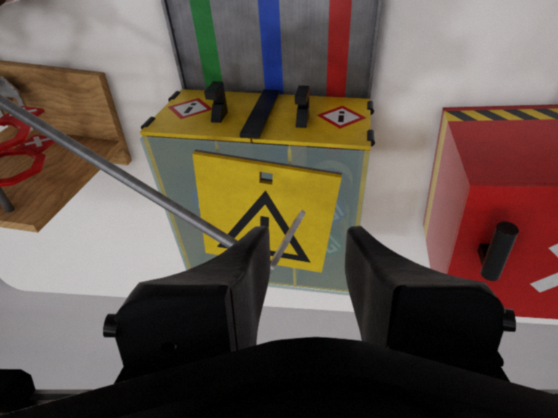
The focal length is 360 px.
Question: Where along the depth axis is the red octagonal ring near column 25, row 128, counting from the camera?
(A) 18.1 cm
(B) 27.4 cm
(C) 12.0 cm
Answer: (B)

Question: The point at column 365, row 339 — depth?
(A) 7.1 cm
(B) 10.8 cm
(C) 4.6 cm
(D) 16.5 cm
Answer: (B)

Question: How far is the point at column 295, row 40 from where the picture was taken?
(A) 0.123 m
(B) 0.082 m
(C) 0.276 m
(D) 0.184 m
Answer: (C)

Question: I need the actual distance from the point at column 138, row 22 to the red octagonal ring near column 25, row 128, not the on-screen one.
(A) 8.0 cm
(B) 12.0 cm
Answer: (B)

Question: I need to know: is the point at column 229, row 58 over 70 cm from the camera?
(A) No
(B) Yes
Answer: (A)

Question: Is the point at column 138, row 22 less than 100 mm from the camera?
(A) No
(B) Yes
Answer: (A)

